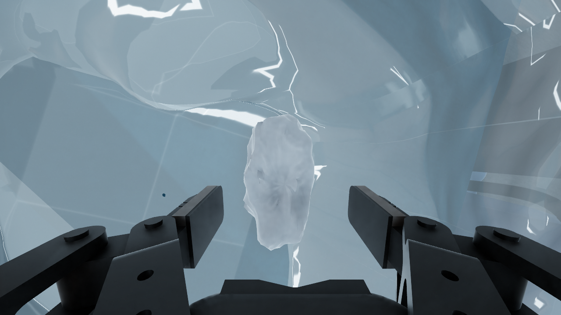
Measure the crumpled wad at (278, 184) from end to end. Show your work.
Actual size: about 8.9 cm
Edge pixels: (278, 247), (280, 115)
Size in pixels = sqrt((280 - 278)^2 + (247 - 115)^2) = 132 px
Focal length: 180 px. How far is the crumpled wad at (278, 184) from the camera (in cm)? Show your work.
Depth = focal length * actual size / size in pixels = 180 * 8.9 / 132 = 12.1 cm
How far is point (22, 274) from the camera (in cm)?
4.0
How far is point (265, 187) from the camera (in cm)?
11.3
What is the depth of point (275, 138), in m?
0.12
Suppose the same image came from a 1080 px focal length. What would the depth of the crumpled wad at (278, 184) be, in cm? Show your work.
Depth = focal length * actual size / size in pixels = 1080 * 8.9 / 132 = 72.8 cm
